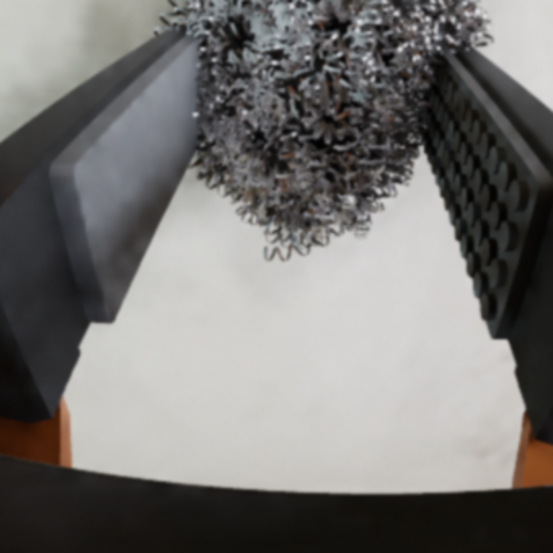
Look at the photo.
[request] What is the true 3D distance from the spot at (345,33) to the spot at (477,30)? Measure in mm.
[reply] 23 millimetres.
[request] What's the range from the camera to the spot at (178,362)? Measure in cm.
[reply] 15 centimetres.
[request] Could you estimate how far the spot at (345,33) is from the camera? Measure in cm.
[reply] 8 centimetres.
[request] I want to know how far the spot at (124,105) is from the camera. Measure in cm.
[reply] 6 centimetres.
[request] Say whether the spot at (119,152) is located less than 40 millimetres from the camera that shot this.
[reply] No.
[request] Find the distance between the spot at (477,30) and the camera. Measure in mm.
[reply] 81 millimetres.
